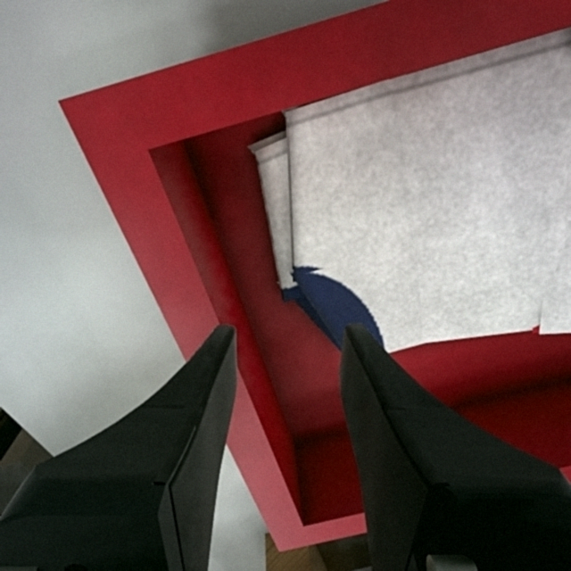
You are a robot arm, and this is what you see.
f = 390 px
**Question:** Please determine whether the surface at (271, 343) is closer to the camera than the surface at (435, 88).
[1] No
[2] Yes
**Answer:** [1]

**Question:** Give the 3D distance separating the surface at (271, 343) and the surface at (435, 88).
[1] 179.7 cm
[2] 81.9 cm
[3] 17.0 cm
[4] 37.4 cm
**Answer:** [3]

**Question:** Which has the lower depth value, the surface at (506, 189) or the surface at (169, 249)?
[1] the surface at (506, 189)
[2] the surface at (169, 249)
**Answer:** [2]

